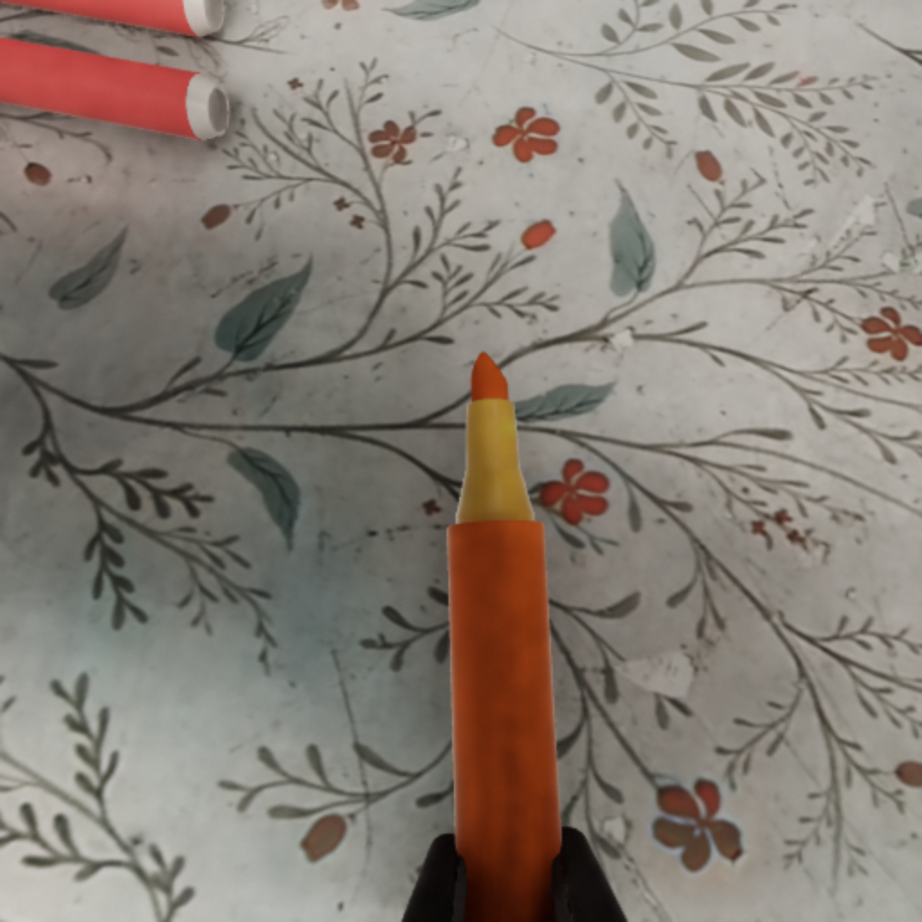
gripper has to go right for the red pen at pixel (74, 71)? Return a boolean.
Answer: false
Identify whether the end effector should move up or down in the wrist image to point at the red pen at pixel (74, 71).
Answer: up
